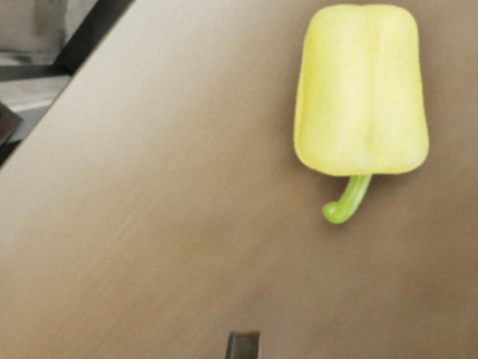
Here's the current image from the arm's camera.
The hand-frame displacement from the fingertips to the yellow bell pepper is 1cm to the left, 5cm up and 6cm forward.
Along the gripper's own axes, point (x=456, y=106) is offset from the fingertips by 4cm to the right, 5cm up and 10cm forward.
